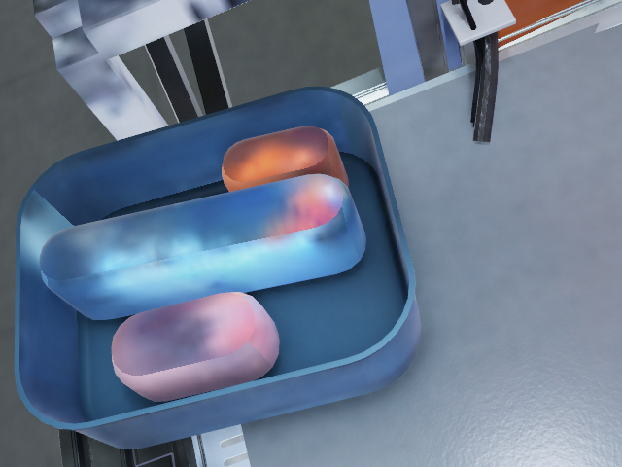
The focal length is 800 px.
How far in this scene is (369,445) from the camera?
434mm

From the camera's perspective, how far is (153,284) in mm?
455

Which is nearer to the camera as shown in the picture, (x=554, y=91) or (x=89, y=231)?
(x=89, y=231)

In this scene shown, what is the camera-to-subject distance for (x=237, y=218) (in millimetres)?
435

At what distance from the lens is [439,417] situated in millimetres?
432

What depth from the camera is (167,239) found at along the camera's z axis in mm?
439

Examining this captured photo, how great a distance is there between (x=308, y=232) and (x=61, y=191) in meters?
0.172

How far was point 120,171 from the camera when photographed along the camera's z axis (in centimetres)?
50.3

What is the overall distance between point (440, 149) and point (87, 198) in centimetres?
22.9

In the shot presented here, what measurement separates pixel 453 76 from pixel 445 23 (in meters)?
0.038

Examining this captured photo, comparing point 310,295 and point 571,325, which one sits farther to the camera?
point 310,295

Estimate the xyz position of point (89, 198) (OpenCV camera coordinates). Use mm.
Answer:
(-143, -22, 517)

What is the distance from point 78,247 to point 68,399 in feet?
0.297

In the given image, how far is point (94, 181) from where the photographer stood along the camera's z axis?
19.95 inches

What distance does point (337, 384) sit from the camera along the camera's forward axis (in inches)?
16.56

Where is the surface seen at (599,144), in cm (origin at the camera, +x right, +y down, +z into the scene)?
(17.5, -5.4, 48.4)

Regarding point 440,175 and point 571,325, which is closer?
point 571,325
